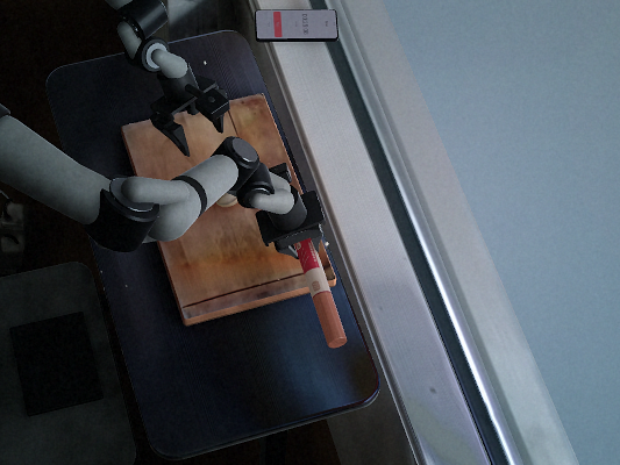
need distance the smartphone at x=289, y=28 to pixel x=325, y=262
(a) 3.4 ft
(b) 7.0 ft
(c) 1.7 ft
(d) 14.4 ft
c
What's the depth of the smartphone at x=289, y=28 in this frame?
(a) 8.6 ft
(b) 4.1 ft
a
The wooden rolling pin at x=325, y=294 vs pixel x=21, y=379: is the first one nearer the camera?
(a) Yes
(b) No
a
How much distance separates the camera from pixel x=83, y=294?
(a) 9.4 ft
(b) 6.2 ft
a
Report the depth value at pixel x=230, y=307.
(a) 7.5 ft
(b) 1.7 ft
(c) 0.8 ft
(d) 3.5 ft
a
